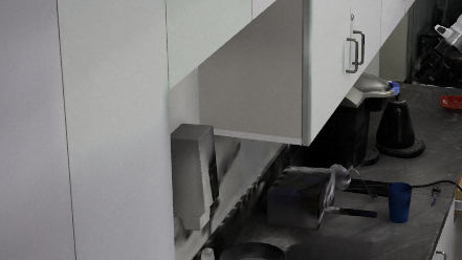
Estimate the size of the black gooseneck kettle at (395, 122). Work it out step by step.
Actual size ≈ 15.8 cm
Edges: (395, 106), (395, 148)
Size in pixels = 148 − 106 = 42 px
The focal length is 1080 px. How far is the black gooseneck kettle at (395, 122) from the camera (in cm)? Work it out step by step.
Distance from the camera = focal length × actual size / size in pixels = 1080 × 15.8 / 42 = 406.3 cm
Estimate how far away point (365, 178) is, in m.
3.822
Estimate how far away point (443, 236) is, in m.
3.668
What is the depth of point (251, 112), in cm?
295.7
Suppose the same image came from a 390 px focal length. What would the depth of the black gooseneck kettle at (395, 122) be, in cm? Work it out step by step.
Distance from the camera = focal length × actual size / size in pixels = 390 × 15.8 / 42 = 146.7 cm
